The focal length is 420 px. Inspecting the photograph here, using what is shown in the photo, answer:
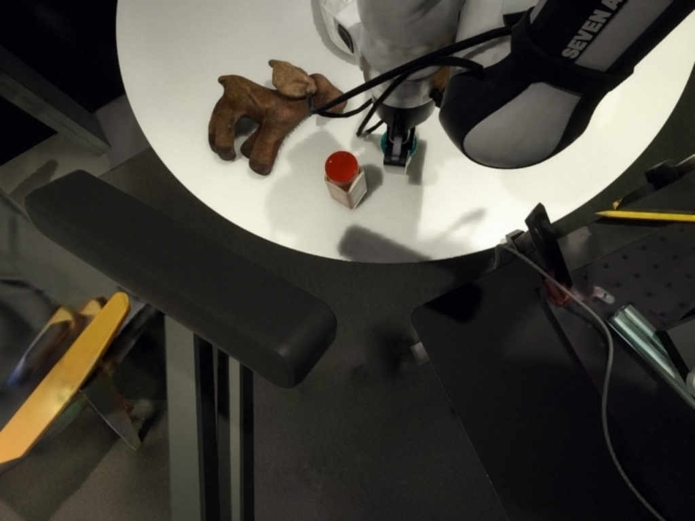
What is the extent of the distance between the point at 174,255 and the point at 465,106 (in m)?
0.208

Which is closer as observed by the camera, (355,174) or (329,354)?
(355,174)

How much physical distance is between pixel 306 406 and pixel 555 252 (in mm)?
1014

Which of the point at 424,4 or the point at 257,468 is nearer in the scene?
the point at 424,4

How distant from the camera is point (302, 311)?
6.87 inches

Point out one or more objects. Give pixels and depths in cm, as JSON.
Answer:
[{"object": "pencil", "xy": [641, 214], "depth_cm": 51.0}, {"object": "red cap spice bottle", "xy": [345, 193], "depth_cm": 57.9}, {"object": "brown plush animal", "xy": [279, 121], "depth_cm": 64.8}]

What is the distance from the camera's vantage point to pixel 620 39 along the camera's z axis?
0.209 m

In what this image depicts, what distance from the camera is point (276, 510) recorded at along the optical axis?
1259 mm

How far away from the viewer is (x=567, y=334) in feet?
1.638

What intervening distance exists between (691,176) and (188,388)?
627mm

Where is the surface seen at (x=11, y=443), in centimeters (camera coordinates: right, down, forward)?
(-65.7, 35.7, 82.3)

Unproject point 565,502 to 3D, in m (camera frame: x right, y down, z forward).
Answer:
(0.248, 0.275, 0.478)

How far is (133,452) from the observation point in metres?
1.340

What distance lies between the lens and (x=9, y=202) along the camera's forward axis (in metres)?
1.111

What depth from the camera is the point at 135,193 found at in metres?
1.523

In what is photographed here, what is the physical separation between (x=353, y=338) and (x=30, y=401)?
2.686 ft

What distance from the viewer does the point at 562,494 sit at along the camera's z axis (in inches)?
18.88

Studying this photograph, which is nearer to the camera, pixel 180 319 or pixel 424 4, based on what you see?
pixel 180 319
